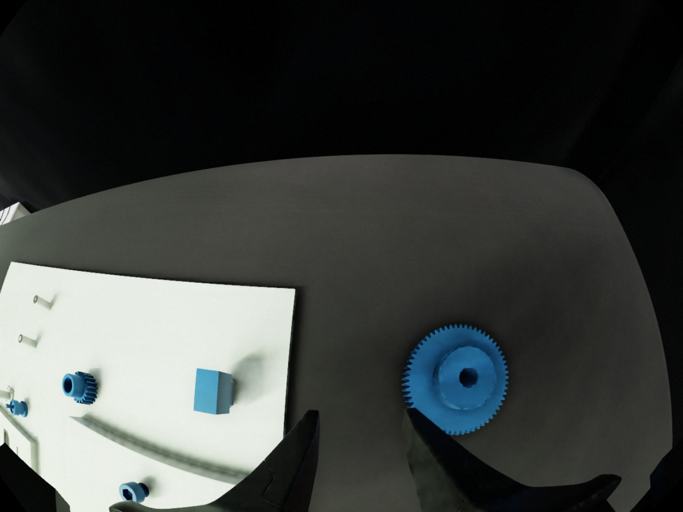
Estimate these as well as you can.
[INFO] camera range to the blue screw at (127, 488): 75mm.
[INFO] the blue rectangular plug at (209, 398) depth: 106mm.
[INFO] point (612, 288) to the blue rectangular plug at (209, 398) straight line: 305mm.
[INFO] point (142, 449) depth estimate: 105mm.
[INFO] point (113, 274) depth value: 171mm.
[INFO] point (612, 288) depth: 162mm.
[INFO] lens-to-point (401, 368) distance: 144mm.
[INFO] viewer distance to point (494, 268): 173mm.
